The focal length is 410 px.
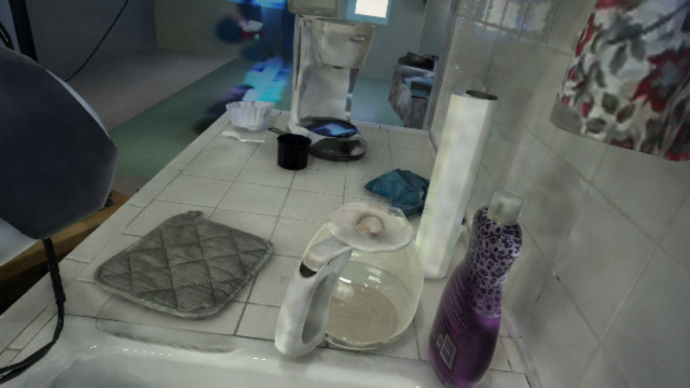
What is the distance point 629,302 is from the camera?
0.355m

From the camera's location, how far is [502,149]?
68.3cm

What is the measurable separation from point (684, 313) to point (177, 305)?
0.498 meters

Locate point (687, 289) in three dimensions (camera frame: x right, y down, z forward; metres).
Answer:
(0.251, 0.070, 0.300)

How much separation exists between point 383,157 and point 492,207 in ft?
2.223

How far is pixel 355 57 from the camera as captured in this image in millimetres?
918

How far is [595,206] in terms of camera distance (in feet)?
1.374

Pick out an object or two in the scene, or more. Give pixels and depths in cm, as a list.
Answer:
- tall roll (445, 215): 57.2 cm
- white paper coffee filter (261, 112): 107.3 cm
- glass coffee pot (349, 288): 43.4 cm
- purple dish soap bottle (461, 354): 41.5 cm
- grey quilted pot holder (214, 274): 55.6 cm
- white coffee maker (332, 46): 89.7 cm

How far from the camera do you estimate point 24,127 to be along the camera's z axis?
184mm

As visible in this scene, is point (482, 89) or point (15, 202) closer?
point (15, 202)

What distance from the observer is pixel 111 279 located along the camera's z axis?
52.1 centimetres

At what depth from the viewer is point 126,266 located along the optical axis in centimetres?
54.7

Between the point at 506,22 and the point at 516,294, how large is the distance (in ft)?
1.629

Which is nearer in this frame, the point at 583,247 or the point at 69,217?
the point at 69,217

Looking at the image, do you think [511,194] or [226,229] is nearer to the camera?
[511,194]

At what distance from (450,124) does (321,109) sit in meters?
0.625

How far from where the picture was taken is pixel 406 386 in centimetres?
45.7

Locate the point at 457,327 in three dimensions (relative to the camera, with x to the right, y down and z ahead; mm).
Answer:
(116, 137, 419)
